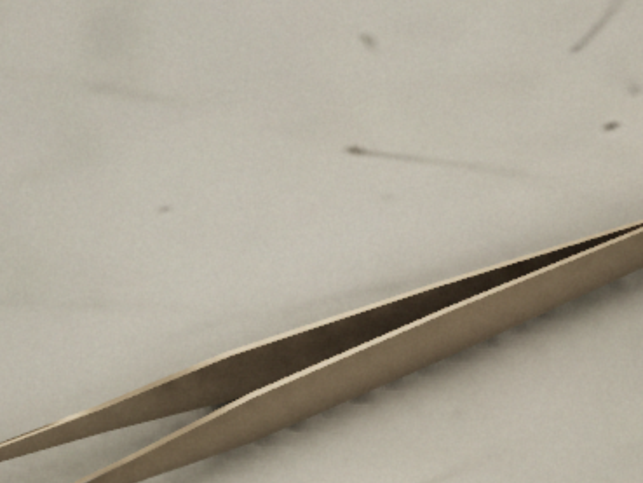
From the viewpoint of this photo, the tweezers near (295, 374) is 45 centimeters away.
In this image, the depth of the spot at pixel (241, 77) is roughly 49 centimeters.
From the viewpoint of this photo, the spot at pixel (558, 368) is 46 centimeters away.
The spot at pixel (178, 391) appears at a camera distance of 45 centimeters.
